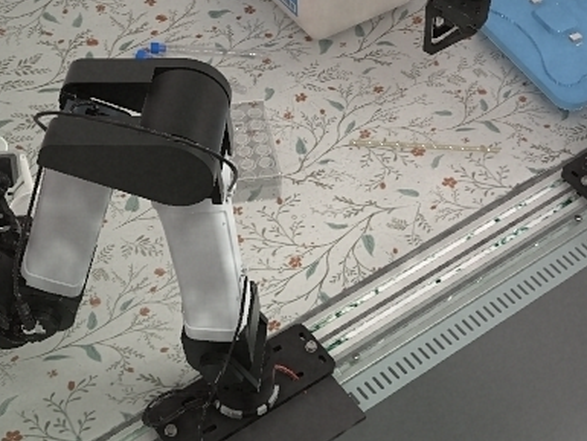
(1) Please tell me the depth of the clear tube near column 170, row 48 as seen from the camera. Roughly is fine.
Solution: around 136 centimeters
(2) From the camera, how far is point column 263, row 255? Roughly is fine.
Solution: around 115 centimeters
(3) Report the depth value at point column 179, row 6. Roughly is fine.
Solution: around 144 centimeters
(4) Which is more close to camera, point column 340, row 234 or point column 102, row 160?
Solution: point column 102, row 160
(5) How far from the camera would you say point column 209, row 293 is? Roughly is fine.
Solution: around 85 centimeters
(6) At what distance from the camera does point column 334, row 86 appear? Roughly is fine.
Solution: around 135 centimeters
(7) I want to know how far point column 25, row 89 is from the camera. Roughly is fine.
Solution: around 131 centimeters
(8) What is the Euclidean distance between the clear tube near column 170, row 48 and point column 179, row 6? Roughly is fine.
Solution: around 11 centimeters
